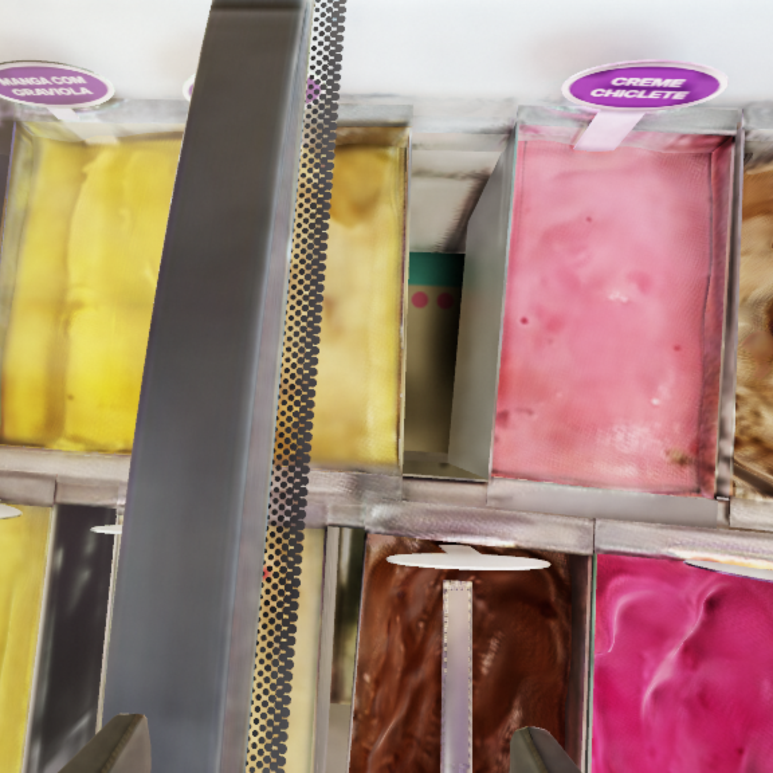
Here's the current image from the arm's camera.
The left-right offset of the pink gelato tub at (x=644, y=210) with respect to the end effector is 171 mm to the right.
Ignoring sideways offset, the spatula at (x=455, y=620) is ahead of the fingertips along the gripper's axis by 182 mm.
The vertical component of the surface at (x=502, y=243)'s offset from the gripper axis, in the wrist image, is 52 mm up.
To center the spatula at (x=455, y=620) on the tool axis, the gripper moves 65 mm to the right and 144 mm down.
